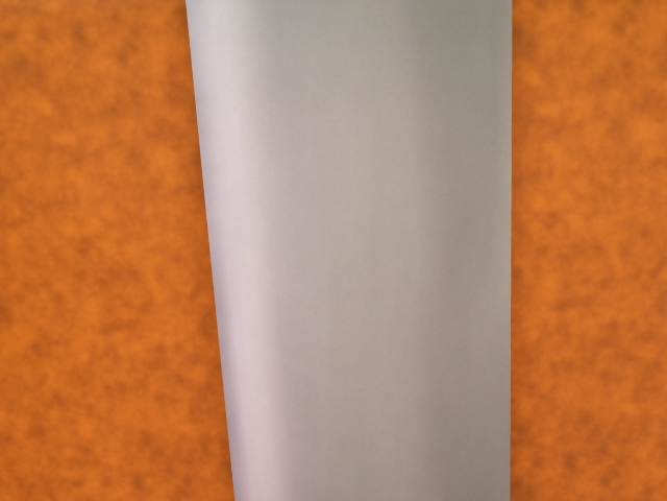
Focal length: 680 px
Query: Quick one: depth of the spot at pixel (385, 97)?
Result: 6.1 centimetres
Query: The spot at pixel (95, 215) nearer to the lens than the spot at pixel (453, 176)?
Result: no
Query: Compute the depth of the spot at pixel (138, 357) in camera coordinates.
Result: 9.7 centimetres
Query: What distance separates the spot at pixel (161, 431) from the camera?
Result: 9.9 centimetres
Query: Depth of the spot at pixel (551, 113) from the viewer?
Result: 8.9 centimetres
